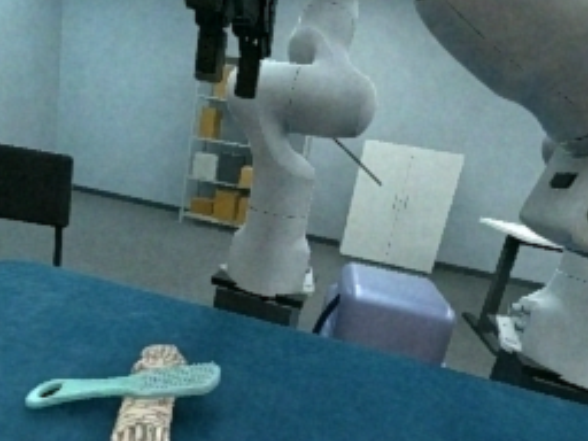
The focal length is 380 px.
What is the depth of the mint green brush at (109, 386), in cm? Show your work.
Actual span ≈ 17.2 cm
Edges: (30, 394), (220, 377)
Apparent span = √((220 - 30)² + (394 - 377)²) = 191 px
Depth = focal length · actual span / apparent span = 380 · 17.2 / 191 = 34.2 cm
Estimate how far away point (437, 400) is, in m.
0.443
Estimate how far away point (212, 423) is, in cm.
34.7
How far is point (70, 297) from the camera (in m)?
0.537
